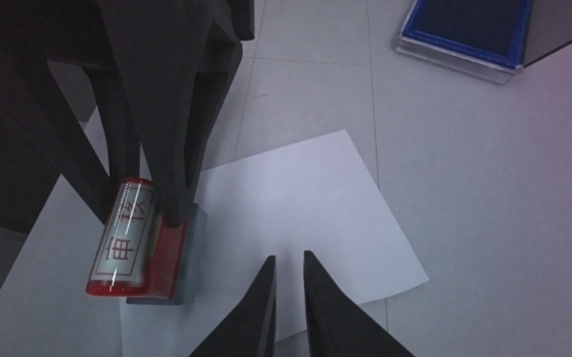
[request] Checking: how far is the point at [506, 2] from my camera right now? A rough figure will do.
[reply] About 22 centimeters.
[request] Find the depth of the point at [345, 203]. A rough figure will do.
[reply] Looks like 15 centimeters.
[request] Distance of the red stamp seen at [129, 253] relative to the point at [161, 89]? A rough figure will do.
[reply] Around 5 centimeters, point to point.
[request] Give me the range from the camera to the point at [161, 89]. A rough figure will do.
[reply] It's roughly 7 centimeters from the lens.
